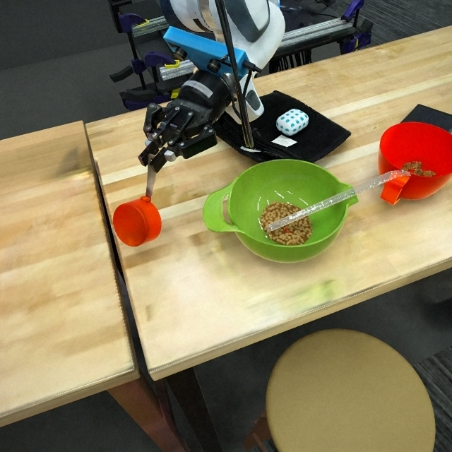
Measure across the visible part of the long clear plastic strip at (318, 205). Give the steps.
True size: about 23.4 cm
Opposite edges: (267, 226), (406, 171)
Size in pixels = sqrt((406 - 267)^2 + (226 - 171)^2) = 149 px
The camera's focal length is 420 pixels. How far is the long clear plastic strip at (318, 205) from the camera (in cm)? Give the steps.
Depth = focal length * true size / size in pixels = 420 * 23.4 / 149 = 66.0 cm
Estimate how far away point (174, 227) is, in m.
0.759
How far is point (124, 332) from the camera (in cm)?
64.0
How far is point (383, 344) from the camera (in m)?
0.932
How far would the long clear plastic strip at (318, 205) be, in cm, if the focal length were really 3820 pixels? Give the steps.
Depth = focal length * true size / size in pixels = 3820 * 23.4 / 149 = 599.9 cm
